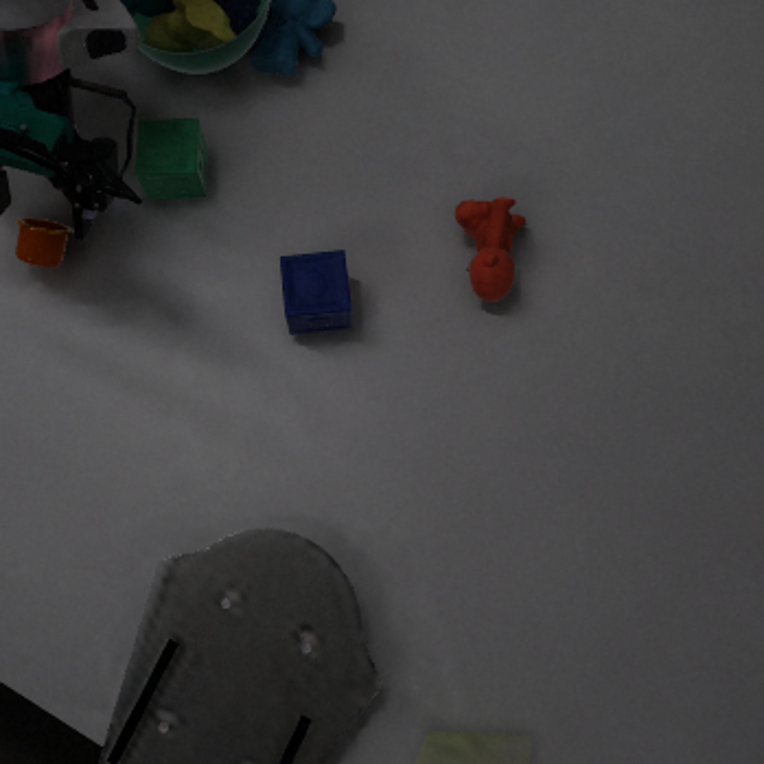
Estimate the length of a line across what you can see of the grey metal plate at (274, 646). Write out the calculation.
Real span ≈ 18.4 cm
Opposite edges: (129, 657), (371, 657)
Apparent span = 371 - 129 = 242 px
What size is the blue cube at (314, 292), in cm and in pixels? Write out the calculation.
Real span ≈ 5.4 cm
Opposite edges: (282, 296), (347, 288)
Apparent span = sqrt((347 - 282)^2 + (296 - 288)^2) = 65 px
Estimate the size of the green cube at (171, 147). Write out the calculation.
Real span ≈ 7.4 cm
Opposite edges: (171, 118), (171, 199)
Apparent span = 199 - 118 = 81 px
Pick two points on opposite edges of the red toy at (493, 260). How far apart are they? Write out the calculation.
Real span ≈ 8.4 cm
Opposite edges: (489, 201), (496, 301)
Apparent span = sqrt((496 - 489)^2 + (301 - 201)^2) = 100 px
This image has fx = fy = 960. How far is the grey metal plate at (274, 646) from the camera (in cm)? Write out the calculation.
Depth = focal length * real span / apparent span = 960 * 18.4 / 242 = 73.0 cm
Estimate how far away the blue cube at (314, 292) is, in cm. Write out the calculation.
Depth = focal length * real span / apparent span = 960 * 5.4 / 65 = 79.8 cm
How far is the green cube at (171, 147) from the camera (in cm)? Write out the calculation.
Depth = focal length * real span / apparent span = 960 * 7.4 / 81 = 87.7 cm
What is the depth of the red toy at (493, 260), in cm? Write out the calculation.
Depth = focal length * real span / apparent span = 960 * 8.4 / 100 = 80.6 cm
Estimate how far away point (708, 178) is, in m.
0.855
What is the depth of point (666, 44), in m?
0.903
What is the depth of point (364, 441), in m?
0.799
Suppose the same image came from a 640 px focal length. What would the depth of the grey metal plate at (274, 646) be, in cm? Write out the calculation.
Depth = focal length * real span / apparent span = 640 * 18.4 / 242 = 48.7 cm
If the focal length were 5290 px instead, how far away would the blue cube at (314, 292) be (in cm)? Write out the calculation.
Depth = focal length * real span / apparent span = 5290 * 5.4 / 65 = 439.5 cm
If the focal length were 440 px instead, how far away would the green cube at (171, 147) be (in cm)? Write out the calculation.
Depth = focal length * real span / apparent span = 440 * 7.4 / 81 = 40.2 cm
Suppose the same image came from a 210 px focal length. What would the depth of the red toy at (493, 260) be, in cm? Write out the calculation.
Depth = focal length * real span / apparent span = 210 * 8.4 / 100 = 17.6 cm
